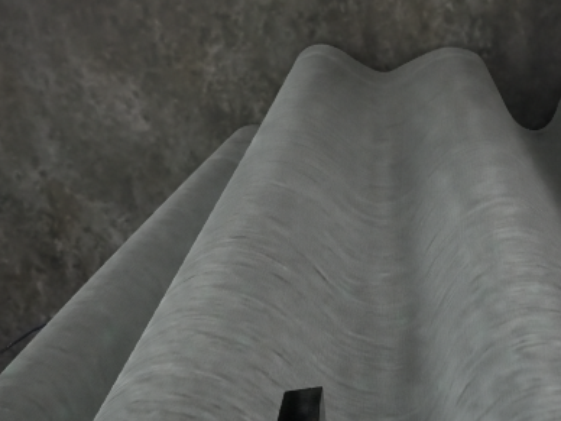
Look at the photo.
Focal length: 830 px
[INFO] the spot at <531, 136> depth estimate: 4.4 feet
[INFO] nearest to cam (the spot at <204, 411>|the spot at <19, 308>): The spot at <204, 411>
[INFO] the spot at <541, 271> to the spot at <531, 136> dist: 3.0 feet
[INFO] the spot at <168, 171> camera depth: 5.2 feet
